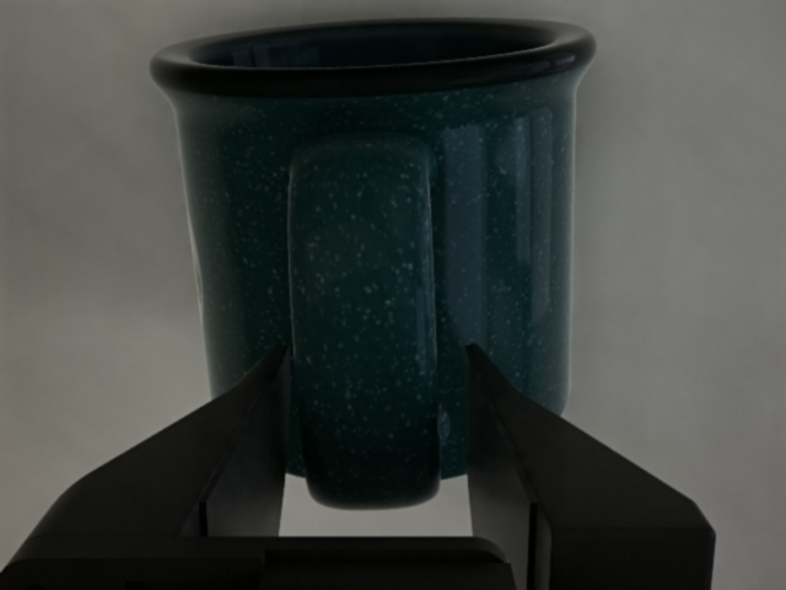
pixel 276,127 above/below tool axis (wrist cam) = 4.9cm up
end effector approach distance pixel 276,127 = 0.5cm
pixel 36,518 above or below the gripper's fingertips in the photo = below
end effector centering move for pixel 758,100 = 11.2cm to the right, 5.0cm up
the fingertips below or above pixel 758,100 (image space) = below
